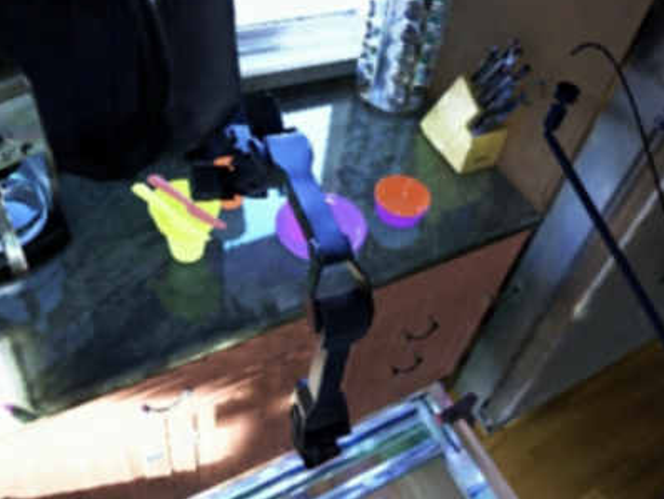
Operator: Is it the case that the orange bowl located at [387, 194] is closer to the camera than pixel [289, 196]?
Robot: No.
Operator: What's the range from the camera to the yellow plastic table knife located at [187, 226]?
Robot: Depth: 1.13 m.
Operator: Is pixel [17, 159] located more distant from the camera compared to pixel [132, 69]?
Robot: No.
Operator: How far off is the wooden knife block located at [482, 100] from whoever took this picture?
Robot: I'd estimate 1.38 m.
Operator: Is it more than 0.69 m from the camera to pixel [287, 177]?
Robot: Yes.
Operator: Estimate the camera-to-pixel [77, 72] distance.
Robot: 1.29 m, roughly.
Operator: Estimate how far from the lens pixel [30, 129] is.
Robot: About 1.05 m.
